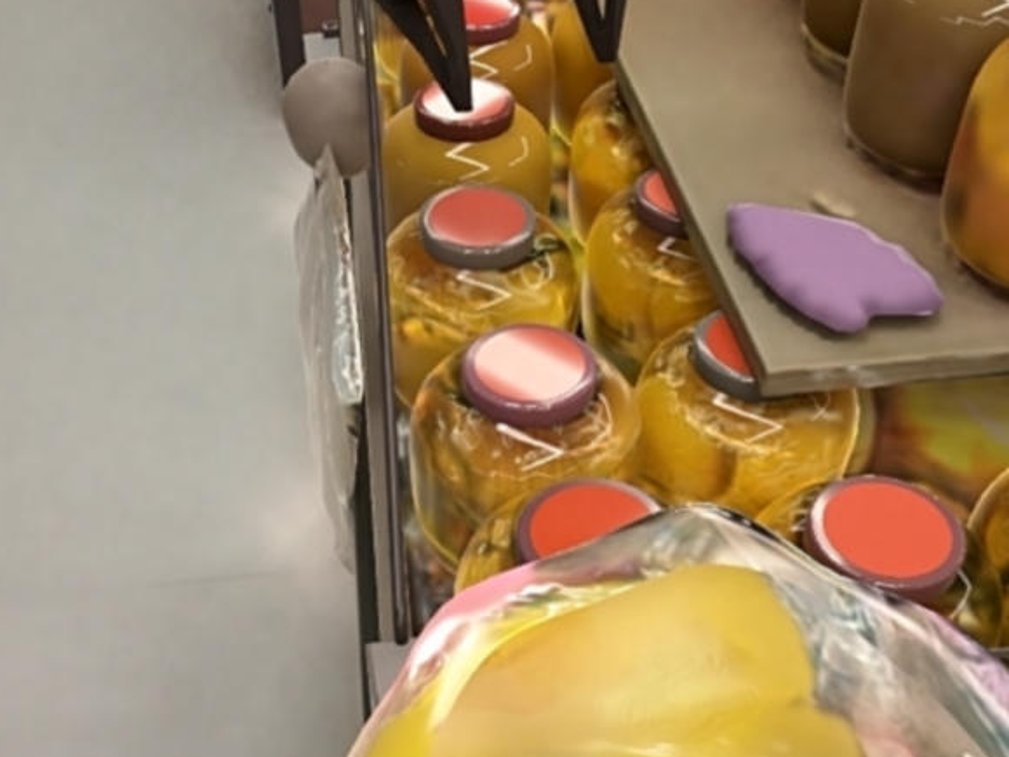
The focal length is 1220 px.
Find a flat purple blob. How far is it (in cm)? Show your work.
Pixel: (781, 241)
Opposite edges: (727, 215), (918, 314)
Size in the image = sqrt((918 - 727)^2 + (314 - 215)^2) = 215 px
True size ≈ 12.5 cm
Distance from the camera = focal length * true size / size in the image = 1220 * 12.5 / 215 = 70.9 cm
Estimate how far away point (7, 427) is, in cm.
181.9
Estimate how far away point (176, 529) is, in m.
1.68
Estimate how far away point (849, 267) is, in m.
0.65
